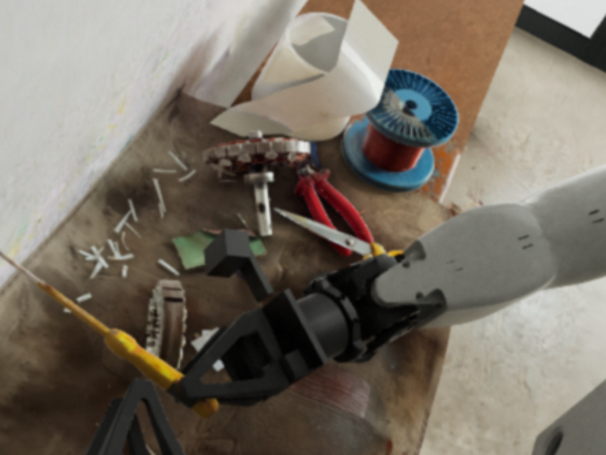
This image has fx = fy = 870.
The yellow screwdriver at <127, 351> has a depth from the camera of sixty-three centimetres.
The stator core at <168, 345> lies at roughly eighty centimetres from the camera.
Looking through the camera, the motor stator at <223, 156> is about ninety-six centimetres away.
In camera coordinates, the scissors at <359, 248> has a depth of one hundred two centimetres.
Comparing how far pixel <74, 298> and the red handled pliers at <304, 190> are from the camera, the farther is the red handled pliers at <304, 190>.
Between the curled white sheet at <349, 74> and pixel <234, 384>, the lens is nearest to pixel <234, 384>.
The estimated depth of pixel <411, 337> from the camera is one hundred centimetres.
